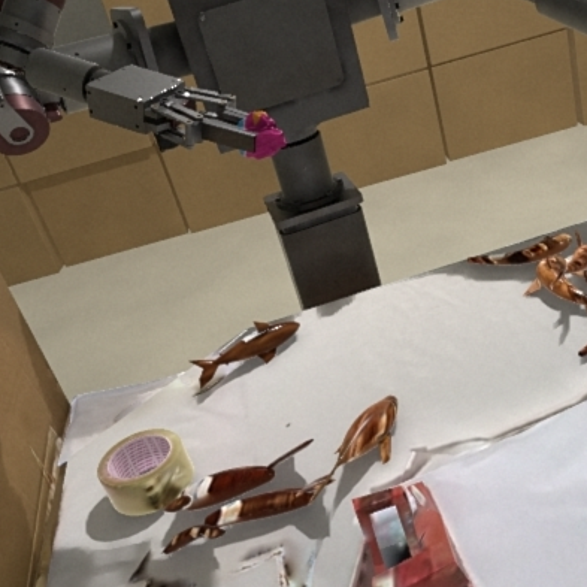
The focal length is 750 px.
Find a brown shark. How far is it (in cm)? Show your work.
Pixel: (563, 242)
Edges: (484, 264), (571, 240)
Size in the image = √((571 - 484)² + (264 - 240)²) = 90 px
Real size ≈ 14.0 cm
Depth = focal length · real size / size in the image = 750 · 14.0 / 90 = 116.7 cm
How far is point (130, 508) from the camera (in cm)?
89.4
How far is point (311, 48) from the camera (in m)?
1.238
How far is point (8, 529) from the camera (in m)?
0.844
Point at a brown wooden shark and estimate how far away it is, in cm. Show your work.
Pixel: (265, 336)
Edges: (198, 380), (294, 321)
Size in the image = √((294 - 198)² + (380 - 321)²) = 113 px
Real size ≈ 17.6 cm
Depth = focal length · real size / size in the image = 750 · 17.6 / 113 = 116.8 cm
